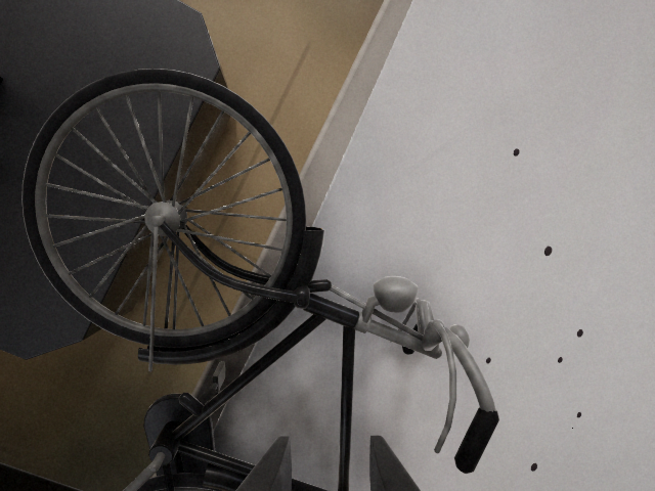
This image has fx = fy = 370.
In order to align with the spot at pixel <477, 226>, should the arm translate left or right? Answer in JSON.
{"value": "right"}
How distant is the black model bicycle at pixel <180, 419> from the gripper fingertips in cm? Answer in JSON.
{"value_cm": 4.6}
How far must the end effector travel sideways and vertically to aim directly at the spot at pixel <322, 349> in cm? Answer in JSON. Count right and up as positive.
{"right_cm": -0.3, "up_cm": 1.3}
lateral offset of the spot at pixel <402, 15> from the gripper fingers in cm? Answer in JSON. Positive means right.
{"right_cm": 2.3}
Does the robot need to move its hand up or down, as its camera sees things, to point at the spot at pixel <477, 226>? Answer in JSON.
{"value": "up"}
